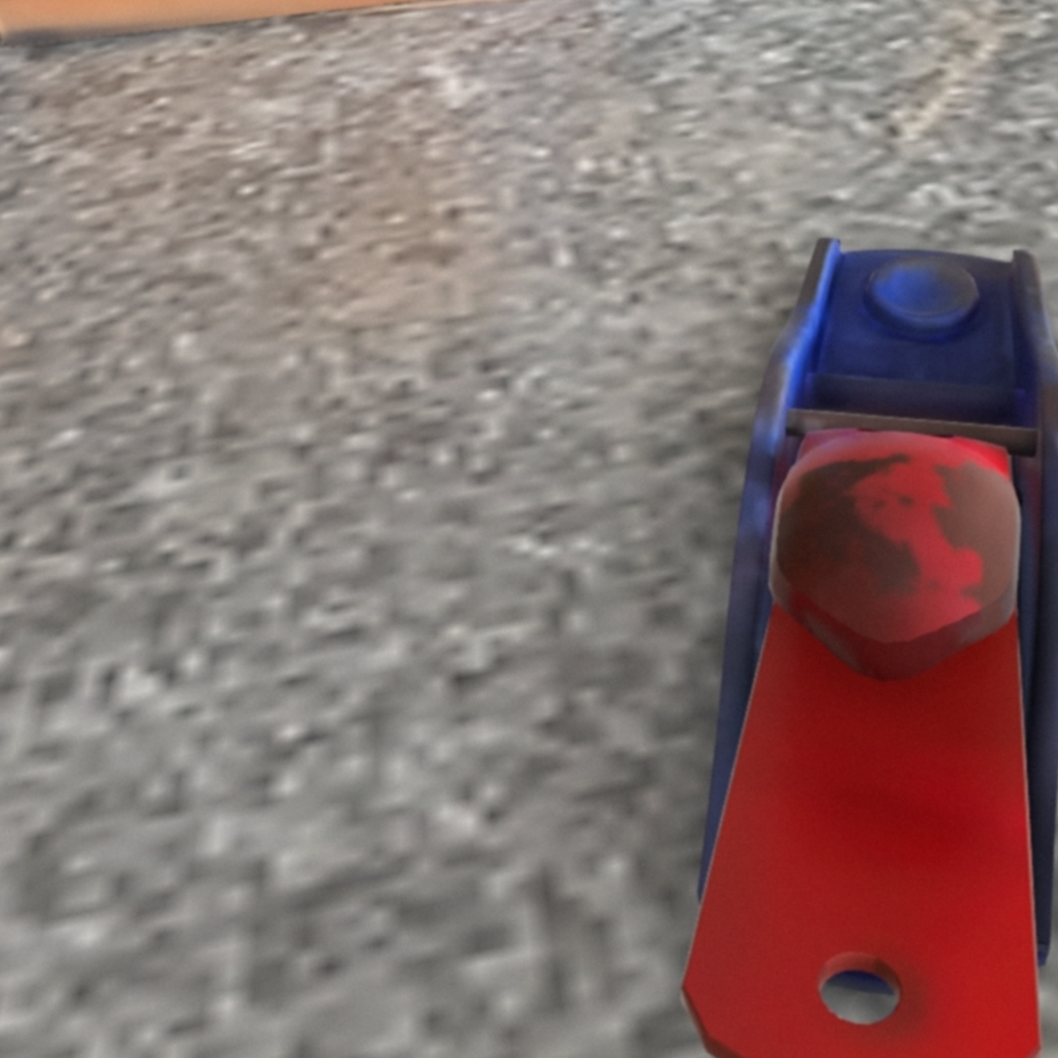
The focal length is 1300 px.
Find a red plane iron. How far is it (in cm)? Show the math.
Location: (839, 770)
Edge pixels: (710, 865), (1031, 856)
Size in pixels = sqrt((1031 - 710)^2 + (865 - 856)^2) = 321 px
Real size: about 3.2 cm
Depth = focal length * real size / size in pixels = 1300 * 3.2 / 321 = 13.0 cm
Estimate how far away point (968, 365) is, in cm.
22.4
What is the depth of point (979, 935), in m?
0.120
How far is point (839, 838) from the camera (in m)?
0.131
